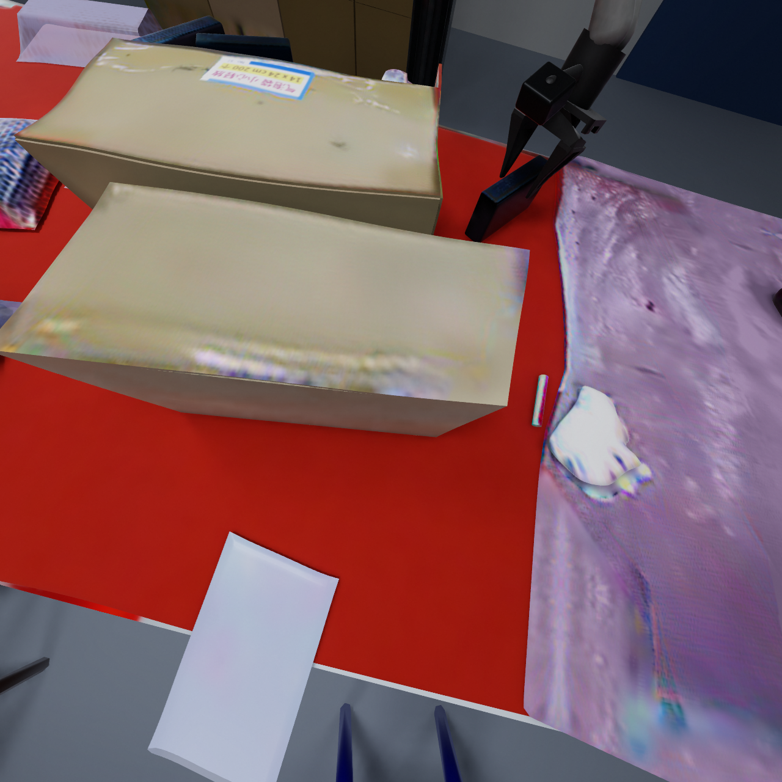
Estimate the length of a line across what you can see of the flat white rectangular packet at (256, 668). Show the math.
Real size ~ 11.8 cm
Edge pixels: (187, 643), (305, 687)
Size in the image = sqrt((305 - 187)**2 + (687 - 643)**2) = 126 px
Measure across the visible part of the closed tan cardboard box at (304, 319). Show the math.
Real size ~ 31.9 cm
Edge pixels: (39, 279), (514, 352)
Size in the image = sqrt((514 - 39)**2 + (352 - 279)**2) = 481 px
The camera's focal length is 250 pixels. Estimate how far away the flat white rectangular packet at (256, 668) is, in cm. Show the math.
Distance from the camera = focal length * real size / size in the image = 250 * 11.8 / 126 = 23.4 cm
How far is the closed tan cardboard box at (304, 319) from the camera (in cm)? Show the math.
Distance from the camera = focal length * real size / size in the image = 250 * 31.9 / 481 = 16.6 cm
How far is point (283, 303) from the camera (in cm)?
17.4
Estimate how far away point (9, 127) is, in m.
0.378
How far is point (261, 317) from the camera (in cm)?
16.9
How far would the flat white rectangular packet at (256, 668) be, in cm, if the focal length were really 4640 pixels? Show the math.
Distance from the camera = focal length * real size / size in the image = 4640 * 11.8 / 126 = 434.5 cm
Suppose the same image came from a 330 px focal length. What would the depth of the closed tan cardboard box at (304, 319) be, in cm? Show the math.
Distance from the camera = focal length * real size / size in the image = 330 * 31.9 / 481 = 21.9 cm
